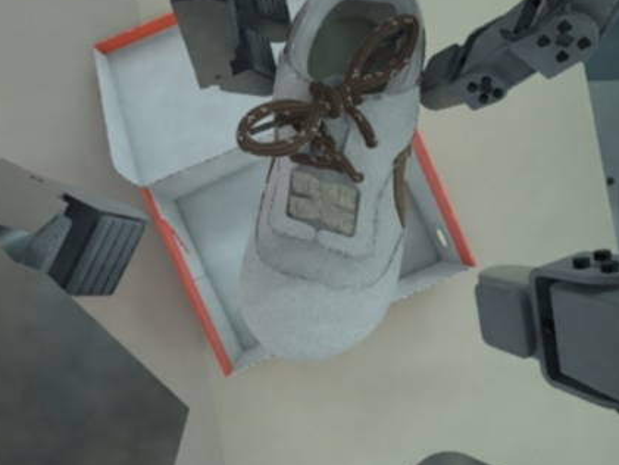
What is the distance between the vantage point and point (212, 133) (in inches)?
15.31

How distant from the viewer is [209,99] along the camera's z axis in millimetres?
407

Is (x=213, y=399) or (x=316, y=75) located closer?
(x=316, y=75)

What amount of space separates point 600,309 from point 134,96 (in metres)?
0.40

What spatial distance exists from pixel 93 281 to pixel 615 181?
2.883 ft

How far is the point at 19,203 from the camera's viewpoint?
0.280ft

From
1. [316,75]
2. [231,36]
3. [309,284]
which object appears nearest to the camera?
[231,36]

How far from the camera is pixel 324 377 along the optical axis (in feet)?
1.51

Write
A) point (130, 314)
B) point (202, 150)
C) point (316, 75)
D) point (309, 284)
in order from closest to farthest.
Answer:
1. point (309, 284)
2. point (316, 75)
3. point (202, 150)
4. point (130, 314)

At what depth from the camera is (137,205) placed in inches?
18.04

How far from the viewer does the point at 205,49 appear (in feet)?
0.65

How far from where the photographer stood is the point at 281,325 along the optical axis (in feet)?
0.72

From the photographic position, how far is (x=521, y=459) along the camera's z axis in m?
0.46

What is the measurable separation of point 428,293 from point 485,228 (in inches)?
3.22

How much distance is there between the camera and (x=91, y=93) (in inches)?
18.08

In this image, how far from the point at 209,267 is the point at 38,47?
25.1cm

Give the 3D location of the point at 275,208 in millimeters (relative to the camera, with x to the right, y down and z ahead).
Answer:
(-15, -10, 215)

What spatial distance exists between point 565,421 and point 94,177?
0.49 m

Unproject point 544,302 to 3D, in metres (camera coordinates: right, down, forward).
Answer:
(0.060, 0.018, 0.127)

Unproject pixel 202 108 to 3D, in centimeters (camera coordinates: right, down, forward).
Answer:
(-8.6, -10.0, 40.4)

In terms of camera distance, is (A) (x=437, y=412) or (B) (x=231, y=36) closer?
(B) (x=231, y=36)

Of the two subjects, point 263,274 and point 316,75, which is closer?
point 263,274

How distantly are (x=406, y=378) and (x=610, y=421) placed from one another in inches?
7.89
